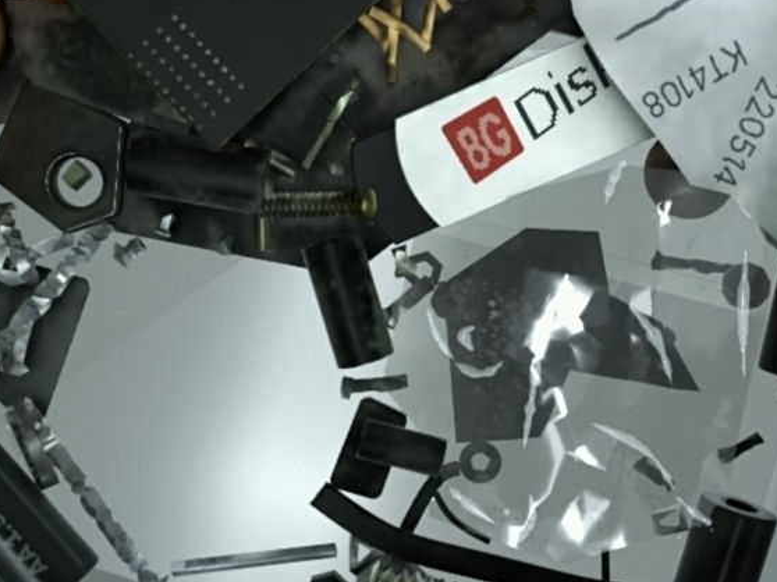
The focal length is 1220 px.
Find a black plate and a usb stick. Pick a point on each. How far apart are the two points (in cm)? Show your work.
Black plate: at (73, 127), depth: about 17.6 cm
Usb stick: at (456, 145), depth: about 16.9 cm
Difference across the image: about 5.5 cm
Depth difference = 17.6 - 16.9 = 0.7 cm
Total distance = sqrt(difference across the image^2 + depth difference^2) = sqrt(5.5^2 + 0.7^2) = 5.5 cm
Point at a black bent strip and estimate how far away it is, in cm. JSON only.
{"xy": [365, 522], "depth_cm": 17.8}
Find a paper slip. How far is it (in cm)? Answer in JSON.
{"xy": [734, 21], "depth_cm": 14.8}
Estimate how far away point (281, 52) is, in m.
0.167
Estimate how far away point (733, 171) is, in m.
0.156
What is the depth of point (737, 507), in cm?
18.0
